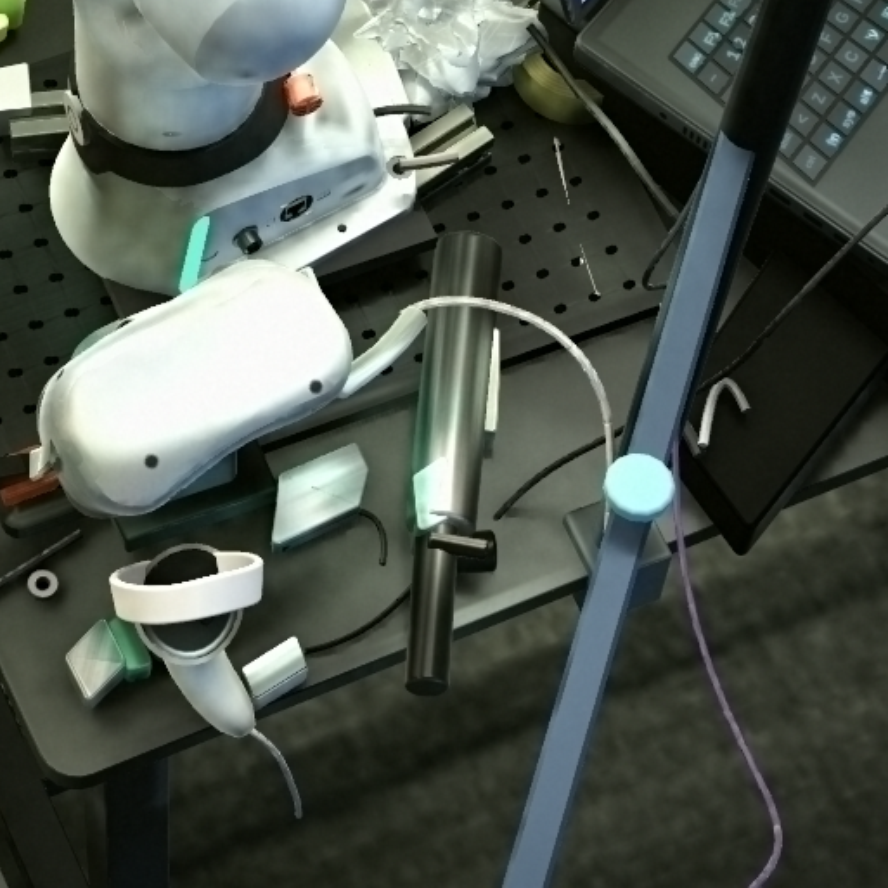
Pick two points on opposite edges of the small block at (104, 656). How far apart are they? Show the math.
Physical size ≈ 3.6 cm
Edge pixels: (89, 630), (119, 683)
Size in the image = √((119 - 89)² + (683 - 630)²) = 61 px
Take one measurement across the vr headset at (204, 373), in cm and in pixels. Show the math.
Physical size ≈ 19.4 cm
Edge pixels: (29, 476), (328, 301)
Size in the image = √((328 - 29)² + (476 - 301)²) = 346 px
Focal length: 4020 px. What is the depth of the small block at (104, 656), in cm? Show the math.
Depth = focal length × physical size / size in the image = 4020 × 3.6 / 61 = 237.2 cm
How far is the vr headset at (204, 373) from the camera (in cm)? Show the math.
Depth = focal length × physical size / size in the image = 4020 × 19.4 / 346 = 225.4 cm
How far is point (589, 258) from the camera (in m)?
2.493
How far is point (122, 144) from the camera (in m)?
2.317
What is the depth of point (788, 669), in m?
3.237
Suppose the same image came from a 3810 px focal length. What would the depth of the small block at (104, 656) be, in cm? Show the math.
Depth = focal length × physical size / size in the image = 3810 × 3.6 / 61 = 224.9 cm
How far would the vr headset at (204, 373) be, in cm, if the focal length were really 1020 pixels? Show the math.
Depth = focal length × physical size / size in the image = 1020 × 19.4 / 346 = 57.2 cm
